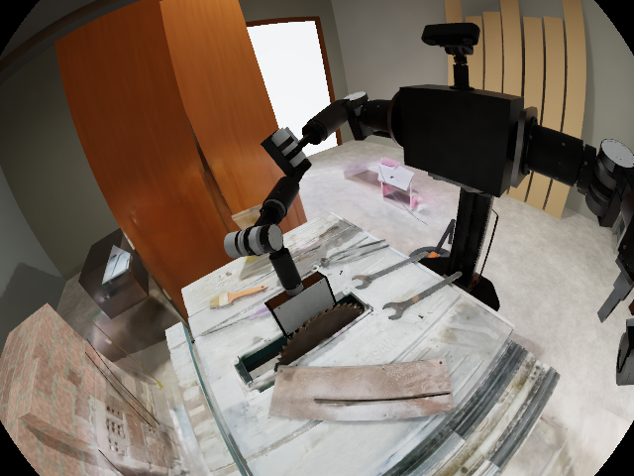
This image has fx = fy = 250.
Which one is more distant from the lens: the orange handled paint brush seen at (222, 300) or the brown throat plate seen at (419, 387)? Use a full sentence. Of the orange handled paint brush seen at (222, 300) and the brown throat plate seen at (419, 387), the one with the larger depth is the orange handled paint brush.
Work out how far the spot at (397, 386) is from the camera's viewpoint. Use a full sentence. The spot at (397, 386) lies at roughly 412 mm from the camera.
What is the depth value of the dark circular saw blade seen at (307, 340)? Use a full sentence. The camera's distance to the dark circular saw blade seen at (307, 340) comes out to 528 mm.
